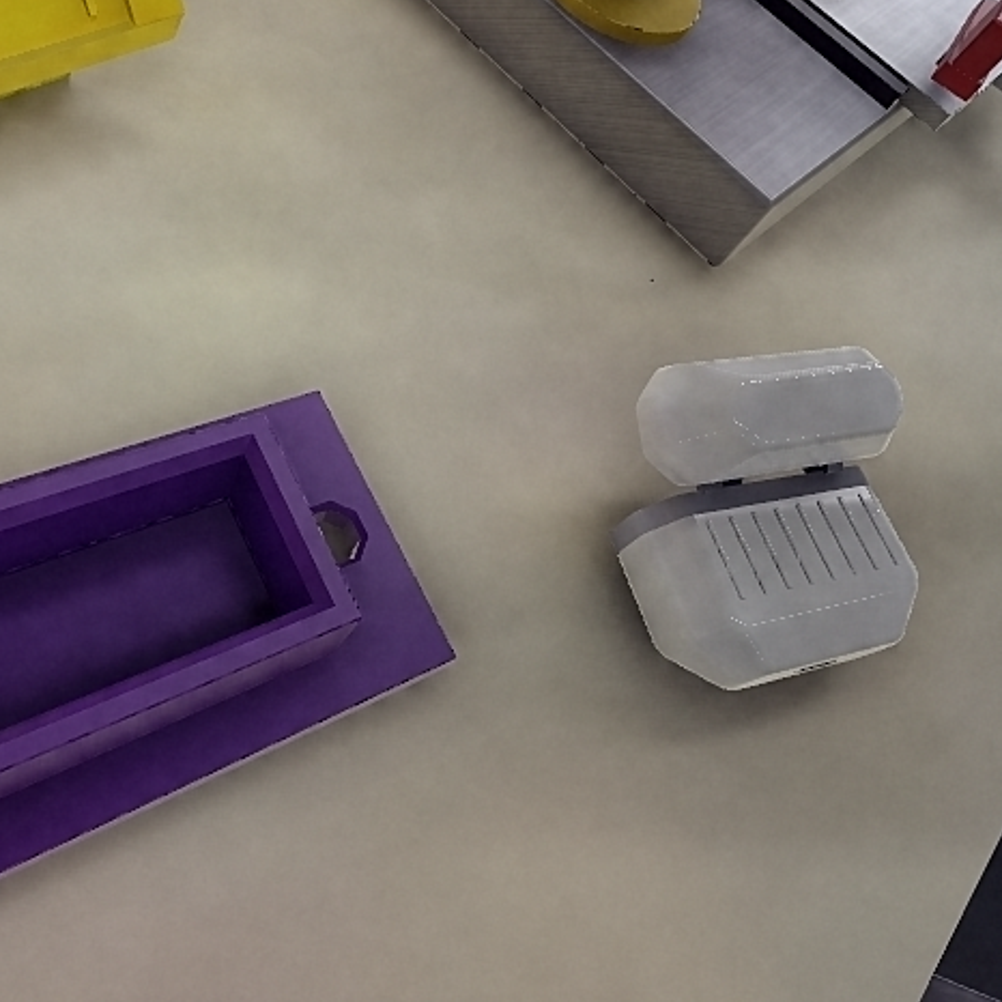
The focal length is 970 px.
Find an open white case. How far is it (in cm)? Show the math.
Location: (738, 620)
Edge pixels: (744, 357), (777, 679)
Size in pixels = √((777 - 744)² + (679 - 357)²) = 324 px
Physical size ≈ 5.3 cm
Depth = focal length · physical size / size in pixels = 970 · 5.3 / 324 = 15.9 cm
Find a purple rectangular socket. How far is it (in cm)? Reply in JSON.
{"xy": [5, 712], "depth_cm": 13.5}
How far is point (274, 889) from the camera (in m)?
0.137
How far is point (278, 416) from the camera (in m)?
0.168
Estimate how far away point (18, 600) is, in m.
0.143
